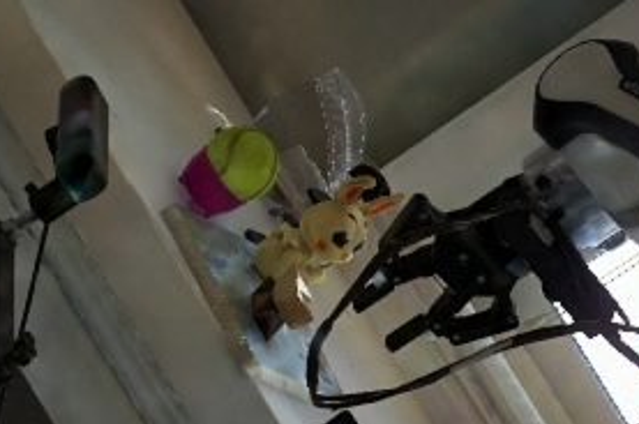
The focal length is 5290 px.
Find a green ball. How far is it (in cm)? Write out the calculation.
Pixel: (234, 157)
Endpoints: (218, 133), (270, 186)
Apparent size = sqrt((270 - 218)^2 + (186 - 133)^2) = 74 px
Actual size: about 6.2 cm
Depth = focal length * actual size / apparent size = 5290 * 6.2 / 74 = 443.2 cm
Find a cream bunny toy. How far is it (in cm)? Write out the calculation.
Pixel: (335, 224)
Endpoints: (310, 207), (350, 259)
Apparent size = sqrt((350 - 310)^2 + (259 - 207)^2) = 66 px
Actual size: about 5.5 cm
Depth = focal length * actual size / apparent size = 5290 * 5.5 / 66 = 440.8 cm
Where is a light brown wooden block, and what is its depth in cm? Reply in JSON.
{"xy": [294, 312], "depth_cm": 426.7}
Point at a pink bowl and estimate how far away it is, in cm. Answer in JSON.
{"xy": [194, 176], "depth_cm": 438.0}
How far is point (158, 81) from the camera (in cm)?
452.7
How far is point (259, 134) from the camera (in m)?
4.377
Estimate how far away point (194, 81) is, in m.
4.631
